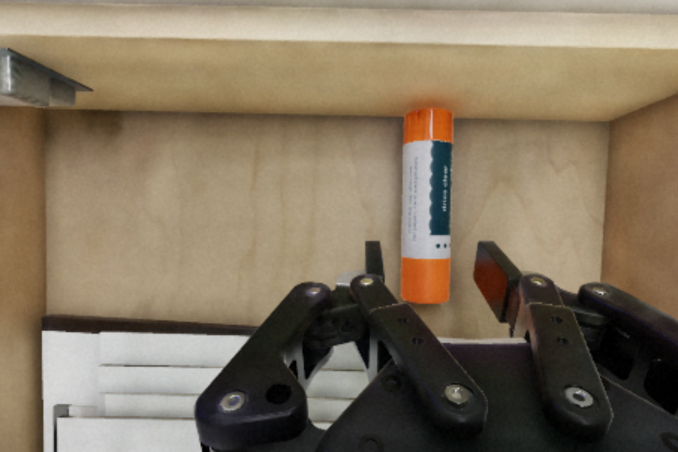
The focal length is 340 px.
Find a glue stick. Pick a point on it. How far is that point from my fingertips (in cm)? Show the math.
Where the fingertips would meet: pixel (427, 257), depth ≈ 17.1 cm
Glue stick: pixel (421, 132), depth ≈ 17.8 cm
Ahead = object depth − fingertip depth = 17.8 − 17.1 = 0.7 cm
Right of the fingertips ≈ -0.1 cm
Down from the fingertips ≈ -6.4 cm
Distance = √(ahead² + right² + down²) = √(0.7² + (-0.1)² + (-6.4)²) = 6.4 cm
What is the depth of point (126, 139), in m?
0.205
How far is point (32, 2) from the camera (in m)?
0.121
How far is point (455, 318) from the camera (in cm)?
20.7
